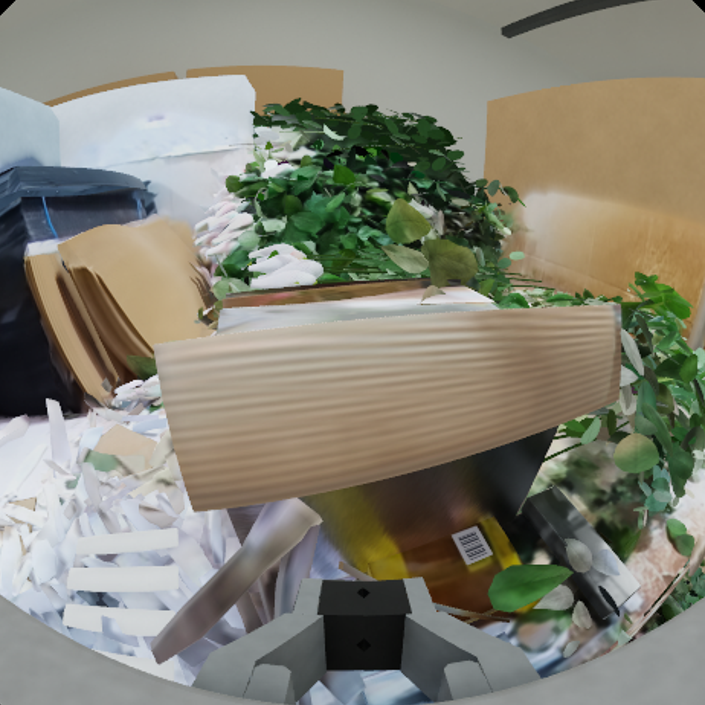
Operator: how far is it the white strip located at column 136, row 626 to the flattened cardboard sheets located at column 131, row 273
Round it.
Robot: 40 cm.
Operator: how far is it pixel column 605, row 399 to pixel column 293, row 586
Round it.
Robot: 18 cm.
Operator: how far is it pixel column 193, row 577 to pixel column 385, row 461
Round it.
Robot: 18 cm.
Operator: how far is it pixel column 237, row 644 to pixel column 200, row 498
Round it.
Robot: 6 cm.
